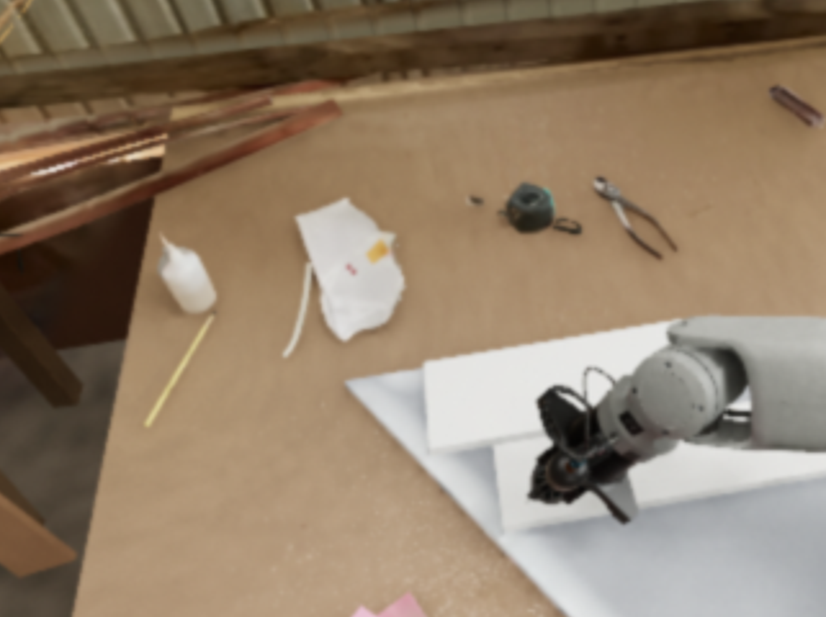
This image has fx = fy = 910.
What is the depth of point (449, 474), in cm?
106.6
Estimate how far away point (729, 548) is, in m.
0.97
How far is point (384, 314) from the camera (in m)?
1.24
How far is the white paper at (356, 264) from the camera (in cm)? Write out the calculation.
Physical span ≈ 11.6 cm
Endpoints: (316, 276), (396, 254)
Span in pixels = √((396 − 316)² + (276 − 254)²) = 83 px
Depth = focal length × physical span / span in pixels = 910 × 11.6 / 83 = 127.2 cm
